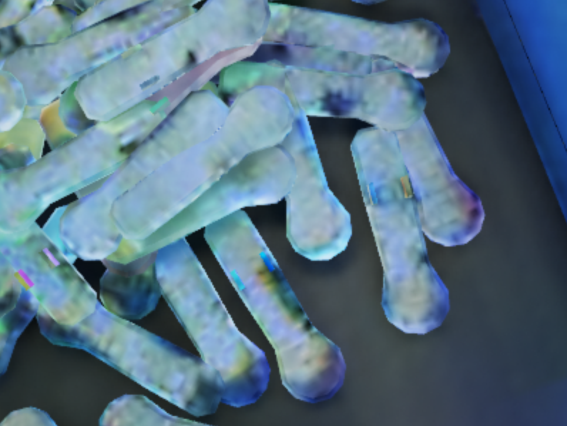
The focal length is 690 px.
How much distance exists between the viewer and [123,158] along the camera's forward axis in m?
0.13

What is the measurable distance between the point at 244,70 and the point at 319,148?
2.2 cm

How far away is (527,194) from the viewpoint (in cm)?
13.8

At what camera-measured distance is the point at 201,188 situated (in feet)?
0.42

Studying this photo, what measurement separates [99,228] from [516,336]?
0.08 metres

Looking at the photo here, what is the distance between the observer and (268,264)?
0.13 m

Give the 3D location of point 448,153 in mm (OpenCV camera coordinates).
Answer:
(32, -12, 140)

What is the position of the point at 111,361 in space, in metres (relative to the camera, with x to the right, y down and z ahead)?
(-0.033, 0.028, 0.133)

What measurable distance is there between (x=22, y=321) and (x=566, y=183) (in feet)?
0.35

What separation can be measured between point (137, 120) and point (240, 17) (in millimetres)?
28

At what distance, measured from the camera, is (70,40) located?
132 millimetres

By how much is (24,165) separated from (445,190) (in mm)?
82

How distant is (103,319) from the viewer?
5.27 inches

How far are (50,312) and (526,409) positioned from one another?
91 millimetres

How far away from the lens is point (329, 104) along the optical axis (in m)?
0.14

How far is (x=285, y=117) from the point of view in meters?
0.13

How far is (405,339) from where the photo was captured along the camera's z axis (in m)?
0.14

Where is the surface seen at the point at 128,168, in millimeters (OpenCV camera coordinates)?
(-29, -8, 128)
